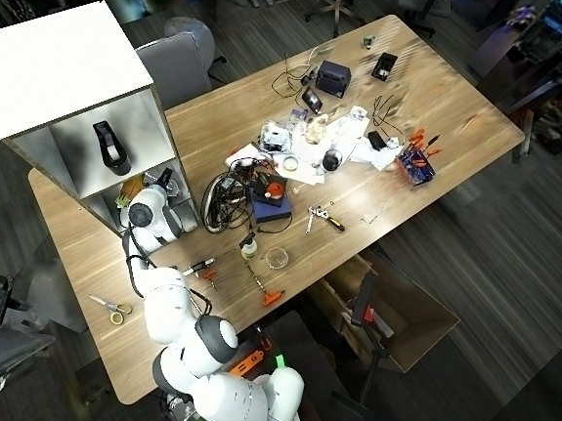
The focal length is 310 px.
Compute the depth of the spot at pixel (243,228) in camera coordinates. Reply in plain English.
The z-distance from the camera to the spot at pixel (243,228) is 153 cm.
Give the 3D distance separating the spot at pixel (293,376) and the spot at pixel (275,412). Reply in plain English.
From the spot at pixel (293,376) to the spot at pixel (275,412) it is 10 cm.
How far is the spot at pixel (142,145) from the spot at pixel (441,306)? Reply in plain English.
The segment joining the spot at pixel (142,145) and the spot at pixel (441,306) has a length of 163 cm.
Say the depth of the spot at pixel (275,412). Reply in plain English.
The z-distance from the camera to the spot at pixel (275,412) is 85 cm.
